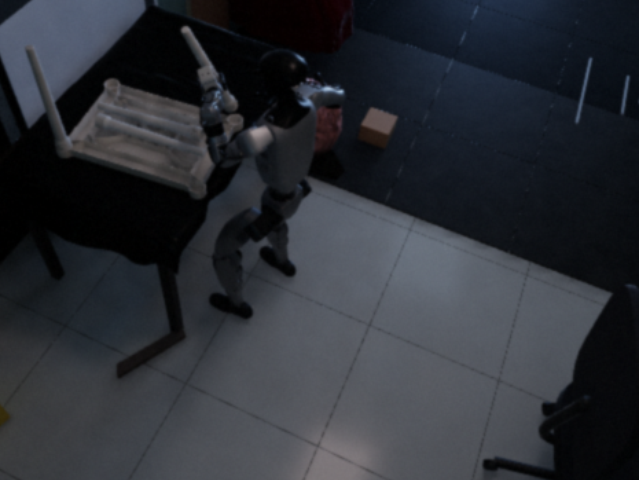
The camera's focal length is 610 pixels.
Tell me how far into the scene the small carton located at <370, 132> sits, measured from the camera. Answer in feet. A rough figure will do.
11 ft.
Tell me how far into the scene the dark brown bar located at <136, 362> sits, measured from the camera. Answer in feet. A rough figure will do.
8 ft.
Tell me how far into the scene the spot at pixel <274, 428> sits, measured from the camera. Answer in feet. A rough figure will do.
8 ft.
